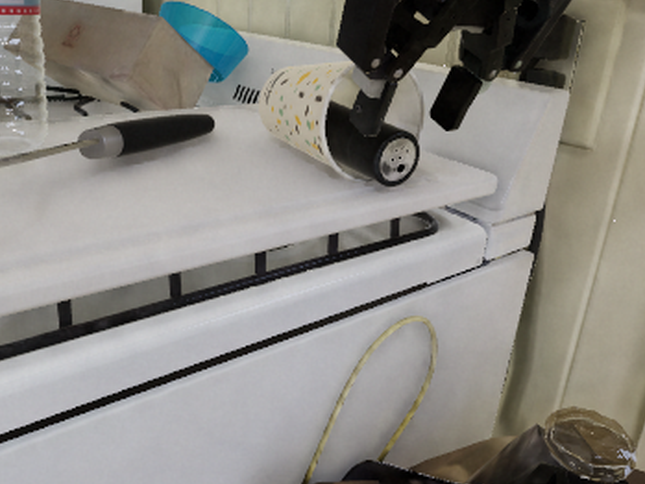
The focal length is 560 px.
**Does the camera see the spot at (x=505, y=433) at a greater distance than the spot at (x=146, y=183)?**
Yes.

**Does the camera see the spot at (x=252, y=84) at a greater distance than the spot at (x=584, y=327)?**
Yes.

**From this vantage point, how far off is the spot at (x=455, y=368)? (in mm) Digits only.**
471

